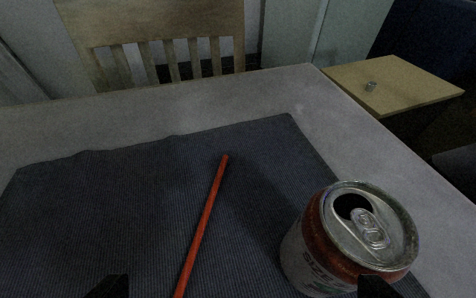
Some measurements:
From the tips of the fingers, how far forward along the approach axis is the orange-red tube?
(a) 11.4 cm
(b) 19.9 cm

a

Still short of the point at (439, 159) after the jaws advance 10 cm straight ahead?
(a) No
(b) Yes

b

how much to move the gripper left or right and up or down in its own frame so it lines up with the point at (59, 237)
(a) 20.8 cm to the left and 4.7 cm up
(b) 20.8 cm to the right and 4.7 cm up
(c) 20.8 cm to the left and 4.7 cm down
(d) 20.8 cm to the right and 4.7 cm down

c

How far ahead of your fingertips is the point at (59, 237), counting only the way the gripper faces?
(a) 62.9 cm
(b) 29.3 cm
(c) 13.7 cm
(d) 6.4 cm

c

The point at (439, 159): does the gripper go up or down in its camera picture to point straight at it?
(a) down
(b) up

b

